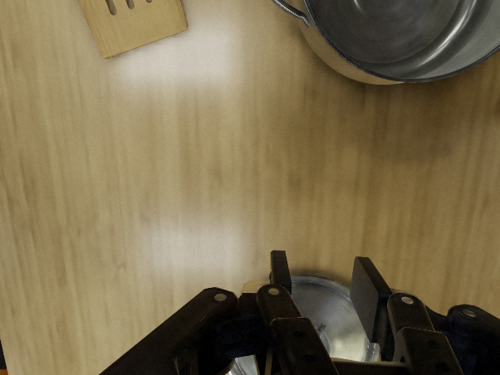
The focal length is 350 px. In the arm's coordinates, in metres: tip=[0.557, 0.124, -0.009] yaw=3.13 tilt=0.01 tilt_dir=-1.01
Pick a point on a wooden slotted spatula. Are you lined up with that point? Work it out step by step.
Wooden slotted spatula: pixel (162, 25)
Going straight down, the gripper lands at: (300, 218)
Error right in the image ≈ -0.096 m
Error up in the image ≈ 0.119 m
Image right, in the arm's axes = (cos(yaw), sin(yaw)) = (cos(3.13), sin(3.13)) = (-1.000, 0.012)
Image up, in the arm's axes = (-sin(yaw), cos(yaw)) = (-0.012, -1.000)
Move = error right × image right + error up × image up = -0.096 × (-1.000, 0.012) + 0.119 × (-0.012, -1.000) = (0.095, -0.120) m
Target = tip + move = (0.557, 0.124) + (0.095, -0.120) = (0.652, 0.004) m
Distance to move = √(0.095² + (-0.120)²) = 0.153 m
Lined up (within 0.02 m)? 0.153 ≥ 0.02, so no
